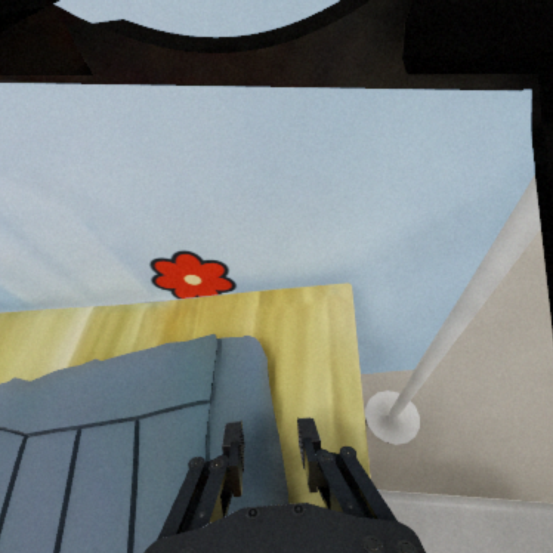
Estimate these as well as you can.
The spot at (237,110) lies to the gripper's left.
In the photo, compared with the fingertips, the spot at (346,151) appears higher.
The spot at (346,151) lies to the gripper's right.
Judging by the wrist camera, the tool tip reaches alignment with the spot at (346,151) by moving up.
